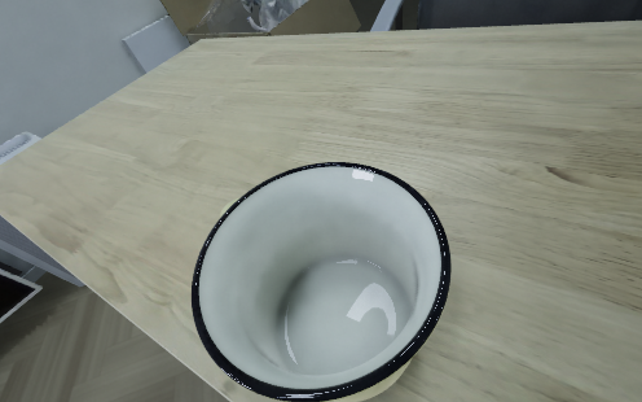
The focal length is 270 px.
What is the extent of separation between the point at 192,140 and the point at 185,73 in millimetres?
258

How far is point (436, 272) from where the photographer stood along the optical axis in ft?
0.285

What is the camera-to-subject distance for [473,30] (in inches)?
15.54

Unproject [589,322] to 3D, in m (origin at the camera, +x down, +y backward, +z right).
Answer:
(0.064, -0.138, 0.140)

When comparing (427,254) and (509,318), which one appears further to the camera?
(509,318)

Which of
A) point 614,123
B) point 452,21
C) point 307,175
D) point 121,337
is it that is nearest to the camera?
point 307,175

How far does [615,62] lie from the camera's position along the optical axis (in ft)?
0.916

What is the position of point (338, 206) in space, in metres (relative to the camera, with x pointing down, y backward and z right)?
(0.004, -0.143, 0.009)

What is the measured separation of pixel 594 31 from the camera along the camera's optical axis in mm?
326

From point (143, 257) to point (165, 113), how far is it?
28.0cm

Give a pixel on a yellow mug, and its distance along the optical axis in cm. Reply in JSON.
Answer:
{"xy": [377, 289], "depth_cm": 16.1}

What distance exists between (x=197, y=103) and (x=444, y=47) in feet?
1.196

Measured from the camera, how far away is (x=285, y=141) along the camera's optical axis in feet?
1.009

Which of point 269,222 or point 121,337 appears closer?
point 269,222

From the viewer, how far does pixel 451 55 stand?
1.183ft

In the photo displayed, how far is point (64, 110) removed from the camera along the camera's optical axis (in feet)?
4.020

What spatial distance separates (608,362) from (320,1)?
69.83 inches

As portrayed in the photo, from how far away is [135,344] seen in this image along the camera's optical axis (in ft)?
3.010
